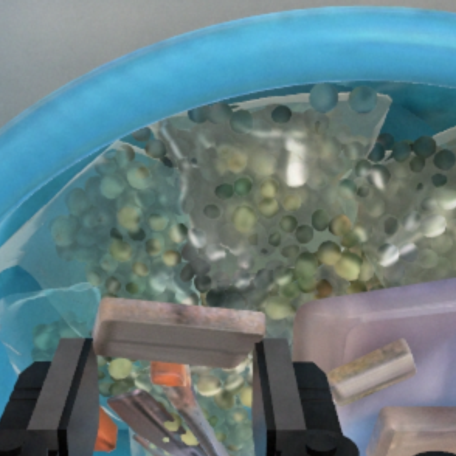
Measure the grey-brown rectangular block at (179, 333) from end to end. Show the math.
Real size ≈ 3.3 cm
Edges: (94, 325), (258, 341)
Size in the image = √((258 - 94)² + (341 - 325)²) = 165 px
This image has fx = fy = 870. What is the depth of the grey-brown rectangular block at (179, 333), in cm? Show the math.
Distance from the camera = focal length · real size / size in the image = 870 · 3.3 / 165 = 17.4 cm
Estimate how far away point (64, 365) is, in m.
0.165
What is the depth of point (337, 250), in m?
0.247
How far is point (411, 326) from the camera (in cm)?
24.7
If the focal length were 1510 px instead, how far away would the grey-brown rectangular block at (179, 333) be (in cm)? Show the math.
Distance from the camera = focal length · real size / size in the image = 1510 · 3.3 / 165 = 30.2 cm
